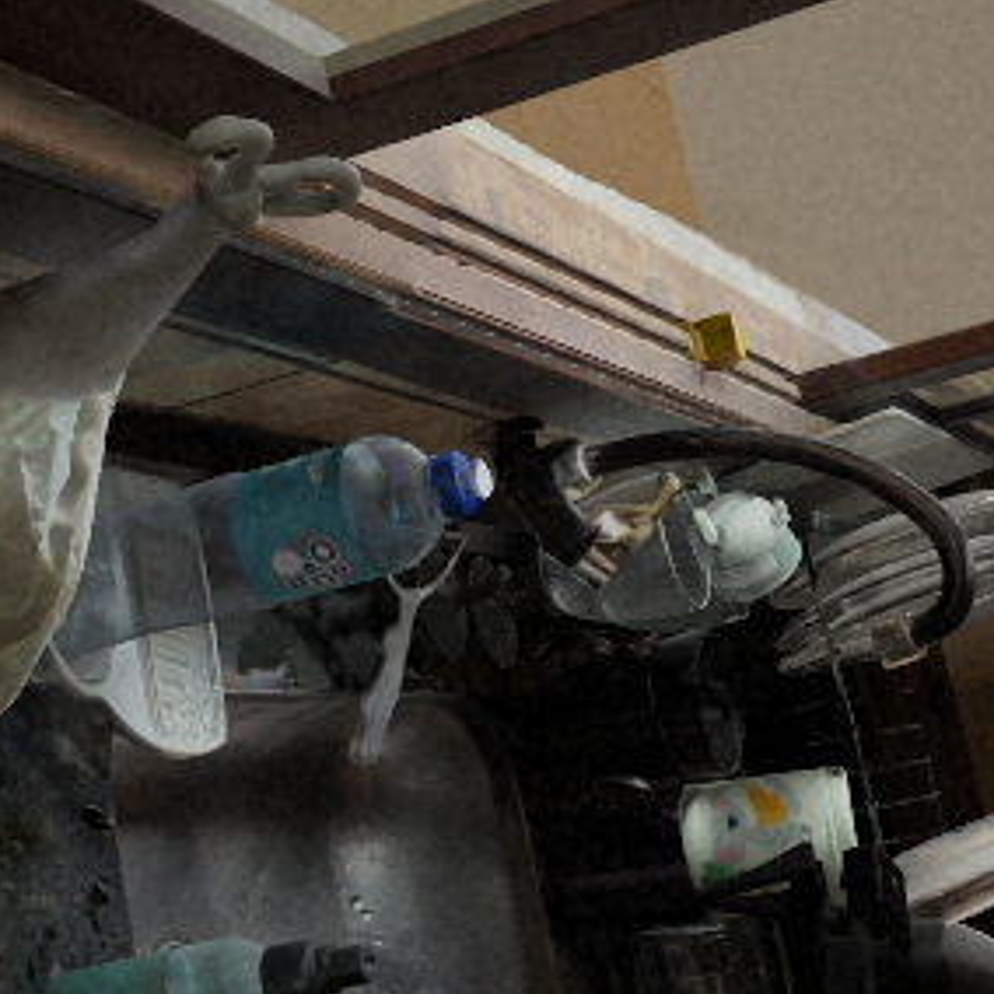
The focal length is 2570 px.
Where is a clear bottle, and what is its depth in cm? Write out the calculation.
Position in the image: (316, 530)
Opposite edges: (223, 476), (260, 611)
Size in the image = √((260 − 223)² + (611 − 476)²) = 140 px
Physical size ≈ 6.5 cm
Distance = focal length × physical size / size in the image = 2570 × 6.5 / 140 = 119.3 cm
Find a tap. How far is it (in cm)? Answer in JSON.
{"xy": [516, 449], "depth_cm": 152.8}
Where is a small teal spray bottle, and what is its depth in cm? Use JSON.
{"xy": [138, 988], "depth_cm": 115.0}
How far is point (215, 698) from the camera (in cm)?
135.0
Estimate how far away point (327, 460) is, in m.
1.18
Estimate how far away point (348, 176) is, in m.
0.98
